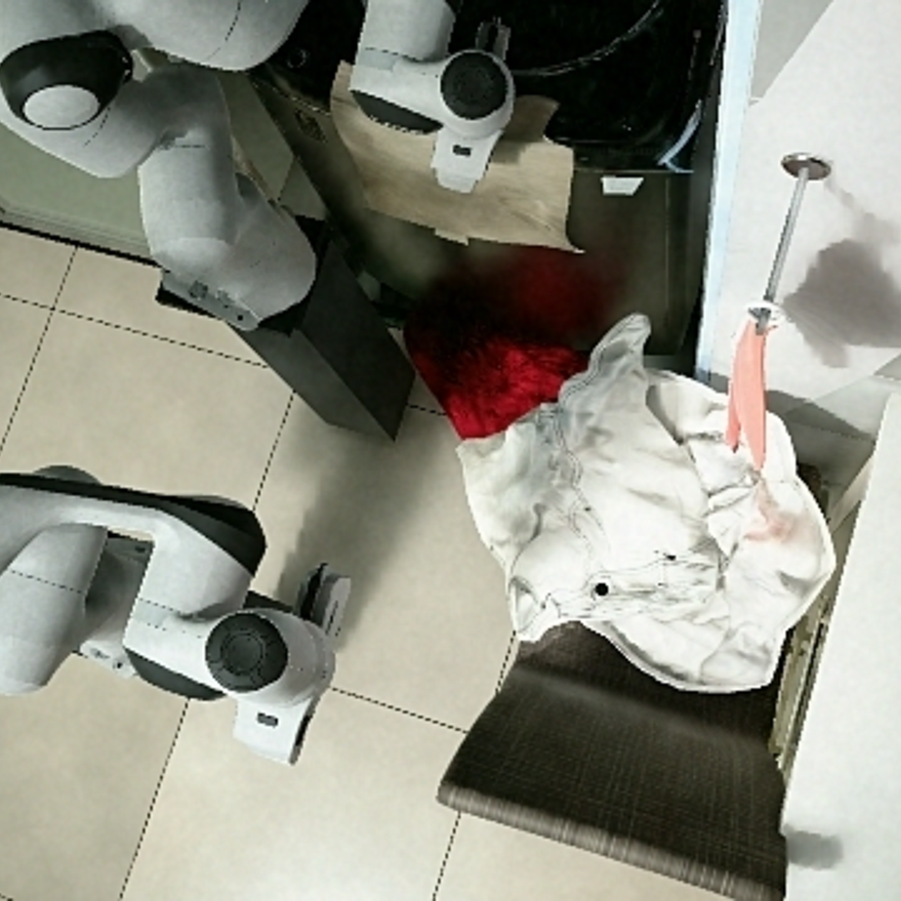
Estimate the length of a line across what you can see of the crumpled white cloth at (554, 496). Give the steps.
Real span ≈ 30.5 cm
Edge pixels: (475, 523), (685, 453)
Span in pixels = √((685 - 475)² + (523 - 453)²) = 221 px
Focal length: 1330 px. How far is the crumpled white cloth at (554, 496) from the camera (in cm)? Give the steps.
Depth = focal length · real span / span in pixels = 1330 · 30.5 / 221 = 183.6 cm
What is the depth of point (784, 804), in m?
1.50
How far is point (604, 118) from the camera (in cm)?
166.7
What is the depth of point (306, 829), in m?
2.40
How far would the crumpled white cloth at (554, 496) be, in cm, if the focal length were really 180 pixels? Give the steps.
Depth = focal length · real span / span in pixels = 180 · 30.5 / 221 = 24.8 cm
